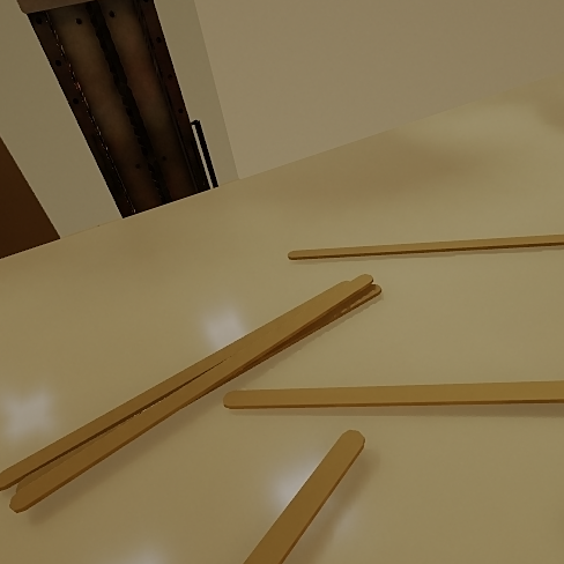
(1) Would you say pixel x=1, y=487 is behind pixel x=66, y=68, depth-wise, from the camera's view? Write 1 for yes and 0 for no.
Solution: 0
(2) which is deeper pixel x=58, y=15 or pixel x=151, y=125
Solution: Pixel x=151, y=125
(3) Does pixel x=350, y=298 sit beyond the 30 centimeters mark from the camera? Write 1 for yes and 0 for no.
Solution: 0
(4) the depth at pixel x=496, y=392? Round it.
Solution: 8 centimeters
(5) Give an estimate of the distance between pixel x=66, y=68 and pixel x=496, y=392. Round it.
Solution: 57 centimeters
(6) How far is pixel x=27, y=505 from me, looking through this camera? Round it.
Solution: 8 centimeters
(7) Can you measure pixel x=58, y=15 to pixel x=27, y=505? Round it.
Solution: 58 centimeters
